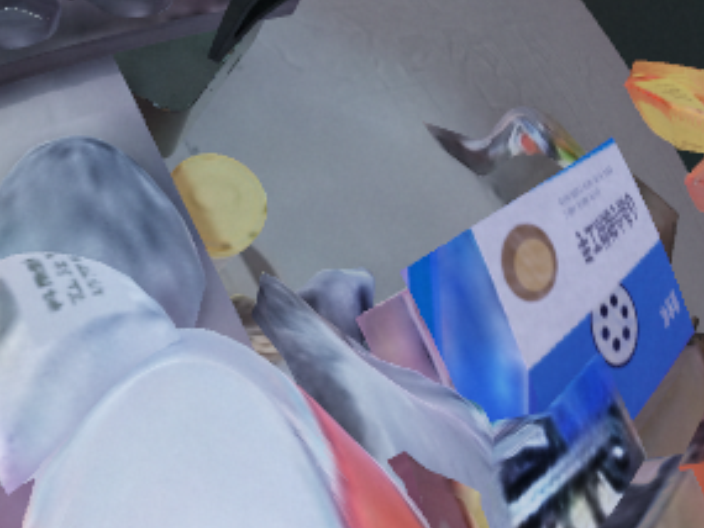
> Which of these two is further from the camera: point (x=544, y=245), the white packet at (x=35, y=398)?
Point (x=544, y=245)
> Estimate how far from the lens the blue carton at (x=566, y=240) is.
Approx. 71.6 cm
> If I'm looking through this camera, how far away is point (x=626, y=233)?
Approx. 79.3 cm
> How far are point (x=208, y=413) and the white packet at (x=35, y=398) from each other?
Approx. 7.0 cm
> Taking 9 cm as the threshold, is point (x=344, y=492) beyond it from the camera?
Yes
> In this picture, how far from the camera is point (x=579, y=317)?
Approx. 68.9 cm
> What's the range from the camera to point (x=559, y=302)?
Approx. 67.7 cm
